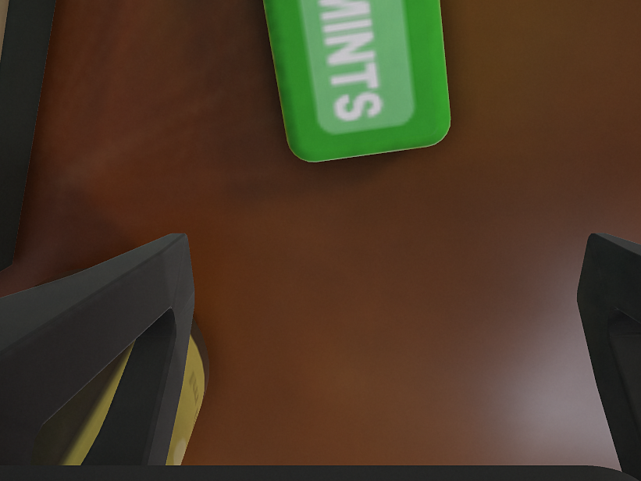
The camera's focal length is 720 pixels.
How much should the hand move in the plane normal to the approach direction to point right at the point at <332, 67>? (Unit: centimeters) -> left 1.1 centimetres; up 0.6 centimetres
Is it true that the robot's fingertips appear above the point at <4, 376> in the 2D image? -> yes
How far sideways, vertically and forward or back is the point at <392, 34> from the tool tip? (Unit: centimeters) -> right 0.6 centimetres; up 1.5 centimetres; forward 9.3 centimetres
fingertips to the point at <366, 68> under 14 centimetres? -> yes
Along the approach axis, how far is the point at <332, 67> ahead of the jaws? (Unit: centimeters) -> 9.1 centimetres
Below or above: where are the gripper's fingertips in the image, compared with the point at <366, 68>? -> below
